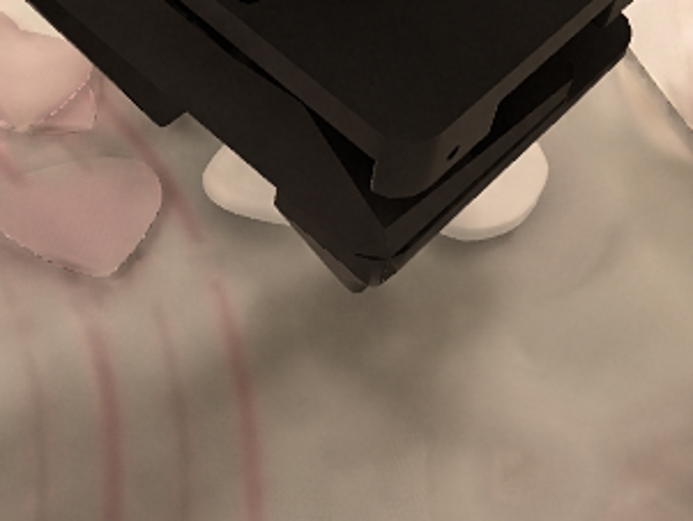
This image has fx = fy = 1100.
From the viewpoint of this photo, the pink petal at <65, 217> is 23.9 cm away.
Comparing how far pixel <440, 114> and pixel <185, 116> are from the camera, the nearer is pixel <440, 114>.
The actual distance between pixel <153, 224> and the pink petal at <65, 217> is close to 1.7 cm.
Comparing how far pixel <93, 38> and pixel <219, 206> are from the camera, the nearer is pixel <93, 38>.
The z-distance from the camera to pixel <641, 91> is 26.9 cm.
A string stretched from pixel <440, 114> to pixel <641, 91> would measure 15.2 cm.
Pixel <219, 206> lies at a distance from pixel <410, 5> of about 11.2 cm.
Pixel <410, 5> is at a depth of 14.1 cm.
